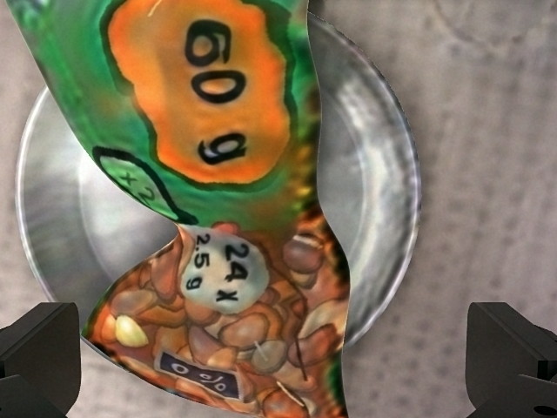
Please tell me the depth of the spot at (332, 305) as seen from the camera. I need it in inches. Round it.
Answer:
It's about 8 in away.
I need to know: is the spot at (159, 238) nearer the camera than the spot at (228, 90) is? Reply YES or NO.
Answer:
NO
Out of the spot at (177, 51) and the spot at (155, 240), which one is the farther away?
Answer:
The spot at (155, 240) is the farther one.
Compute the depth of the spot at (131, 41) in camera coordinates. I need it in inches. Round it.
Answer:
It's roughly 7 in from the lens.
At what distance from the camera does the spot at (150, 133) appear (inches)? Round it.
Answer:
7 in.
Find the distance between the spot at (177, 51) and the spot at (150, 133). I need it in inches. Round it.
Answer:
My estimate is 1 in.
